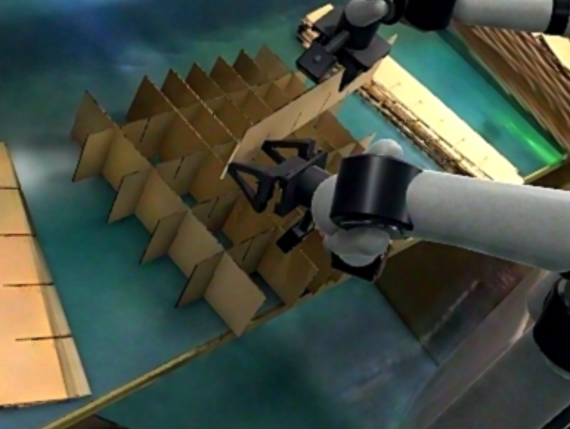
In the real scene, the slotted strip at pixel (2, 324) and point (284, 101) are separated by 66 centimetres, point to point.
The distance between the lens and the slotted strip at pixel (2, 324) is 131 centimetres.
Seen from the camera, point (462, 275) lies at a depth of 270 centimetres.
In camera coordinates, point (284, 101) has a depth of 174 centimetres.
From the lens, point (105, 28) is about 181 centimetres away.
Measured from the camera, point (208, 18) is 196 centimetres away.
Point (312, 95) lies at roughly 149 centimetres from the camera.
